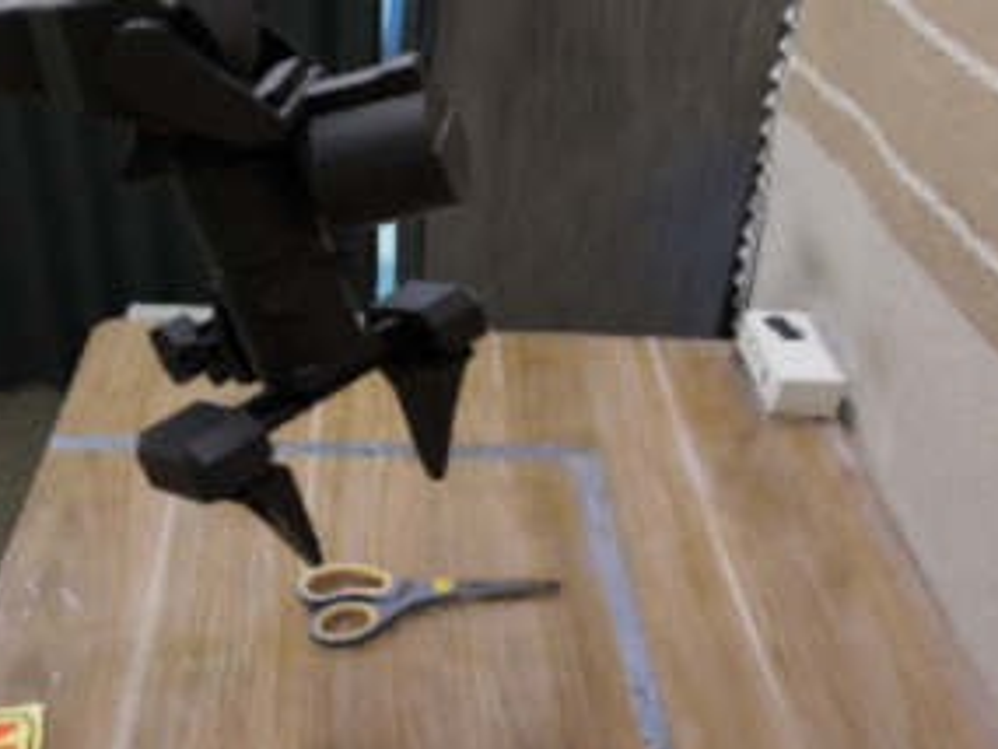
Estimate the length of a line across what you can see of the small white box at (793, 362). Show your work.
True span ≈ 8.5 cm
Edges: (753, 382), (826, 346)
Span in pixels = √((826 − 753)² + (382 − 346)²) = 81 px
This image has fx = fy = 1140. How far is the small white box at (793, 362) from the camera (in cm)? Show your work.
Depth = focal length × true span ÷ span in pixels = 1140 × 8.5 ÷ 81 = 119.6 cm
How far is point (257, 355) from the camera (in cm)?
54.9
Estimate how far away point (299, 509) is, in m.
0.559
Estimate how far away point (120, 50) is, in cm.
45.7
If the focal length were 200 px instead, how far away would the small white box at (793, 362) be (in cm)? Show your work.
Depth = focal length × true span ÷ span in pixels = 200 × 8.5 ÷ 81 = 21.0 cm
